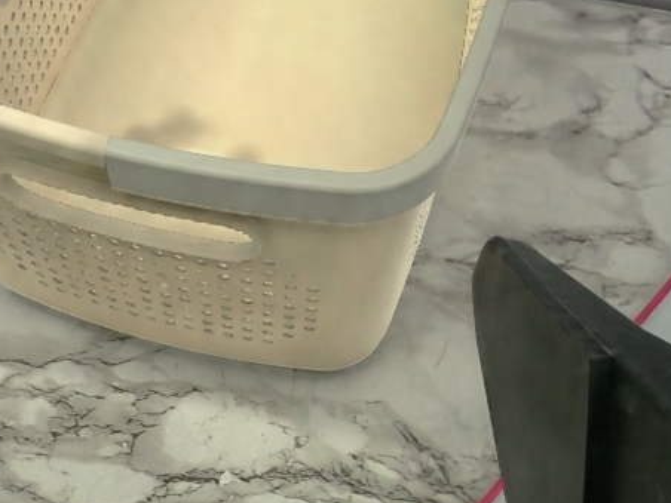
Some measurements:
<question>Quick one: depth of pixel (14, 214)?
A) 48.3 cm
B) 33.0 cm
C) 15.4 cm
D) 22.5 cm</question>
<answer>A</answer>
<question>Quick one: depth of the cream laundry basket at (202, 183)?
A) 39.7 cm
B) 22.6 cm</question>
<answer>A</answer>
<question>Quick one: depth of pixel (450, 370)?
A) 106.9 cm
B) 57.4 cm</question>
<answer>B</answer>
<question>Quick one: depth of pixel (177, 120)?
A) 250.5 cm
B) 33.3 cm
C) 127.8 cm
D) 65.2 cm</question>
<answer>D</answer>
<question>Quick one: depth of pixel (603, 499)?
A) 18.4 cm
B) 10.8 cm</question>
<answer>B</answer>
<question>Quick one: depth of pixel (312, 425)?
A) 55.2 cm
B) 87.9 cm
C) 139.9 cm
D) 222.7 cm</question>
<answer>A</answer>
